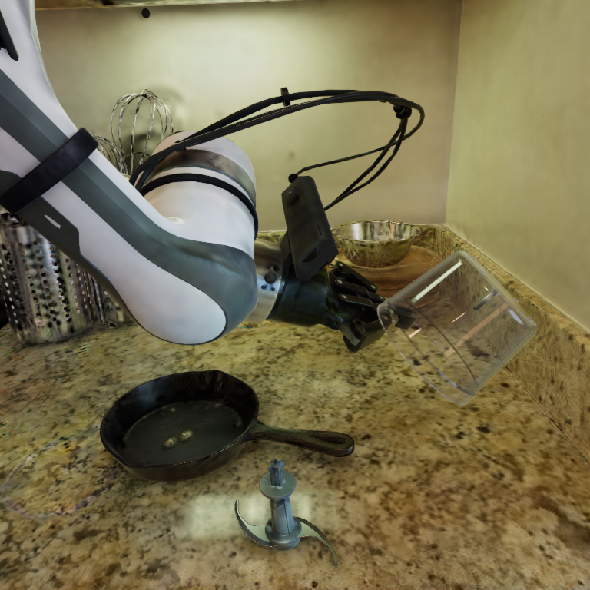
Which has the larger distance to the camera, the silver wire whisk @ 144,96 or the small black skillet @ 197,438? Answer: The silver wire whisk
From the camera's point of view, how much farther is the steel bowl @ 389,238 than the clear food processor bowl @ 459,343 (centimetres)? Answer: Approx. 37.0 cm
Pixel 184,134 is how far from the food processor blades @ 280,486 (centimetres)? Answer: Approx. 28.4 cm
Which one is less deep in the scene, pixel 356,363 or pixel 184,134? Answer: Pixel 184,134
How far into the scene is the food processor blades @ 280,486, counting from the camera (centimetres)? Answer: Approx. 35.2 cm
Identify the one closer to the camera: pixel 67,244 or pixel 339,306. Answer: Pixel 67,244
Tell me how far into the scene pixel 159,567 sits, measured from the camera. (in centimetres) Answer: Approx. 35.8 cm
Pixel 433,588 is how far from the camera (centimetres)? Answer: Approx. 33.4 cm
